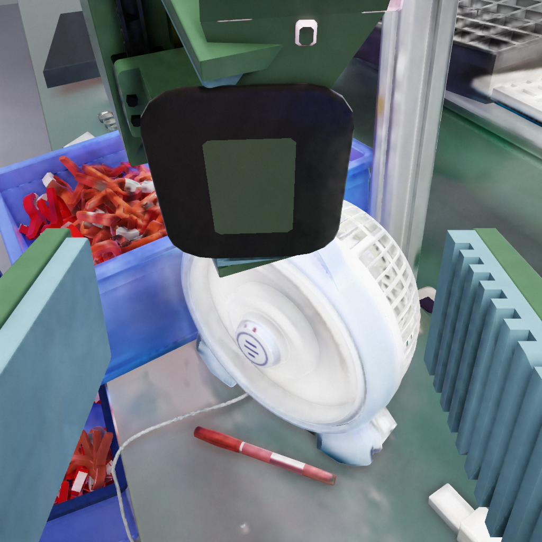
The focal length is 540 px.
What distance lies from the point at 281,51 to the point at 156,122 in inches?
0.91

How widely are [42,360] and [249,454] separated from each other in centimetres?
48.2

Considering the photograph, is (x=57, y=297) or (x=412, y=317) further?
(x=412, y=317)

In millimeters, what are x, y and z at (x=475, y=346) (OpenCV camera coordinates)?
(26, 10, 69)

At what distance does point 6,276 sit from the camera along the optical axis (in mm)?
67

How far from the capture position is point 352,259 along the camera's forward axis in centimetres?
39.6

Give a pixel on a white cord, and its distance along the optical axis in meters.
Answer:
(233, 401), 0.566 meters

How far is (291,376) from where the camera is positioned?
474 millimetres

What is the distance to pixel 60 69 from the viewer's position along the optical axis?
128.7 centimetres

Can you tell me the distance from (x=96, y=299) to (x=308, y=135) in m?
0.044

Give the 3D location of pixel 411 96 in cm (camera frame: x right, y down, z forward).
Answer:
(12.2, -15.1, 47.0)

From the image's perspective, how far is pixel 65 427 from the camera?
0.070 metres

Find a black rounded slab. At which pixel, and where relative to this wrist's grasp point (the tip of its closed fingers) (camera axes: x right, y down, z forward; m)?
(246, 200), offset (-0.005, -0.018, 0.021)

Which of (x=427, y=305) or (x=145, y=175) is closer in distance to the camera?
(x=427, y=305)

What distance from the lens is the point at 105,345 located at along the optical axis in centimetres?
8.6

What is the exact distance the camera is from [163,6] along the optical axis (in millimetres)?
166

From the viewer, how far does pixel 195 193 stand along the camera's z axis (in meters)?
0.103

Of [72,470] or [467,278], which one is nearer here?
[467,278]

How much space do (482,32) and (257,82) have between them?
4.398ft
